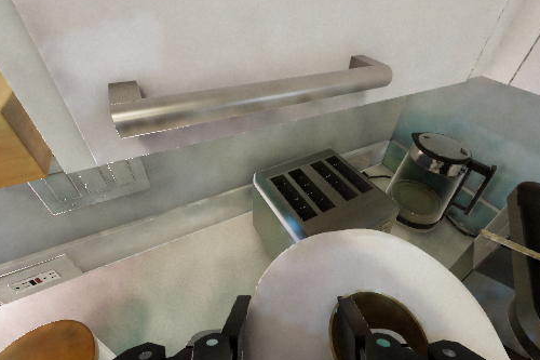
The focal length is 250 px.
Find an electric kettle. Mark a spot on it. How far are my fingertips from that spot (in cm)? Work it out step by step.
Where the fingertips would meet: at (294, 313), depth ~ 12.7 cm
Electric kettle: at (427, 167), depth ~ 62.1 cm
Forward = object depth - fingertip depth = 62.1 - 12.7 = 49.4 cm
Right of the fingertips ~ 34.3 cm
Down from the fingertips ~ -5.4 cm
Distance = sqrt(forward**2 + right**2 + down**2) = sqrt(49.4**2 + 34.3**2 + (-5.4)**2) = 60.4 cm
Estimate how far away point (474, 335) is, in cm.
11.1
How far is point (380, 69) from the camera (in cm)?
17.3
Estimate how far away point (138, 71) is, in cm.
12.6
